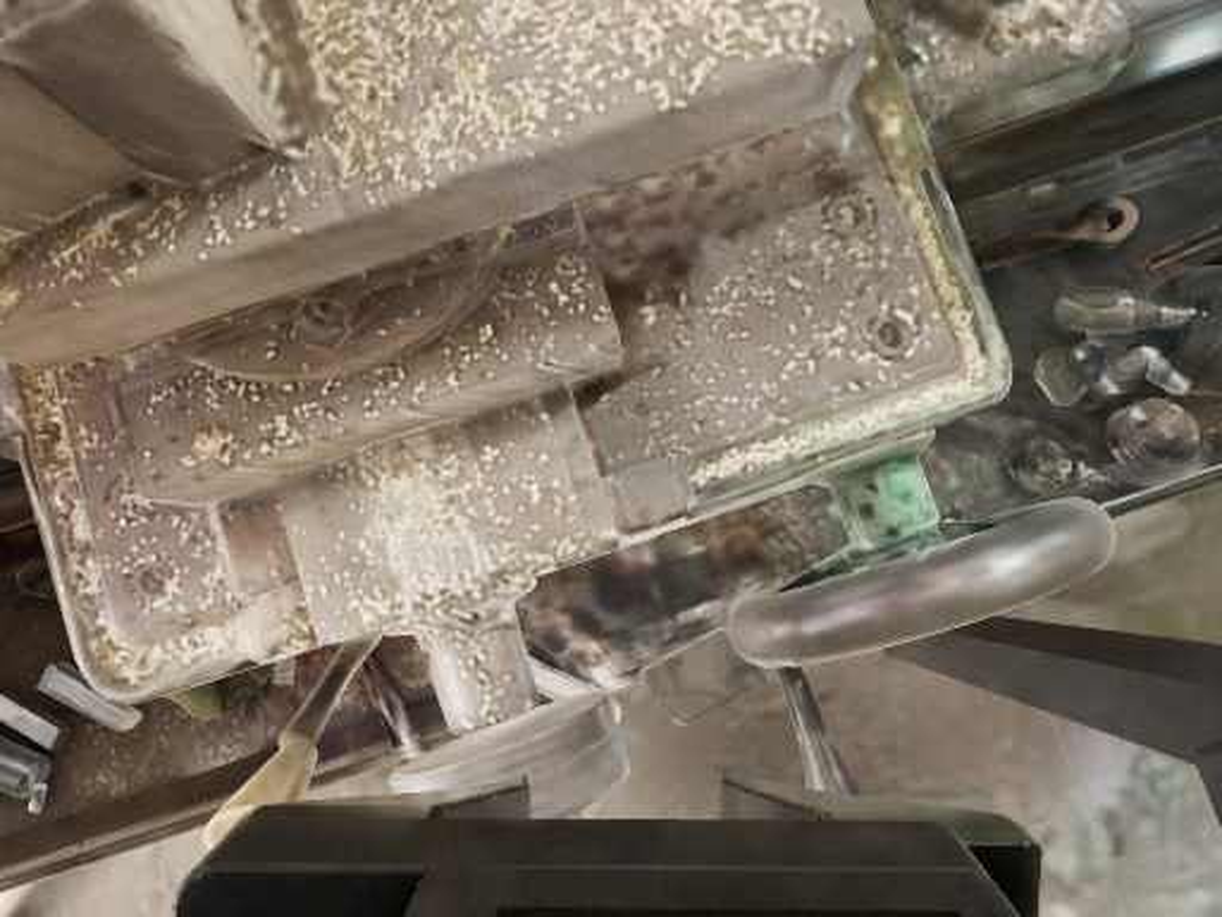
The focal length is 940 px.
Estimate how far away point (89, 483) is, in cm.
25.3
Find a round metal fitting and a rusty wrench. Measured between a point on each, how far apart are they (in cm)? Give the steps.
Round metal fitting: at (1032, 471), depth ≈ 47.6 cm
Rusty wrench: at (1099, 220), depth ≈ 48.7 cm
Offset across the image ≈ 13.5 cm
Depth offset = 48.7 − 47.6 = 1.1 cm
Straight-line distance = √(offset across the image² + depth offset²) = √(13.5² + 1.1²) = 13.5 cm
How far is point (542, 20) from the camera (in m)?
0.174
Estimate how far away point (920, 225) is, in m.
0.254
